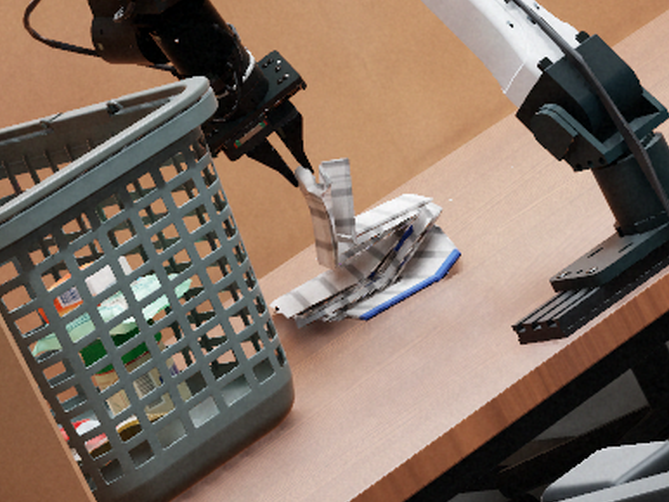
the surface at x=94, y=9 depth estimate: 3.70 metres
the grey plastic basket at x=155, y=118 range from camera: 3.36 metres
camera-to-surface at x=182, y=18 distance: 3.62 metres
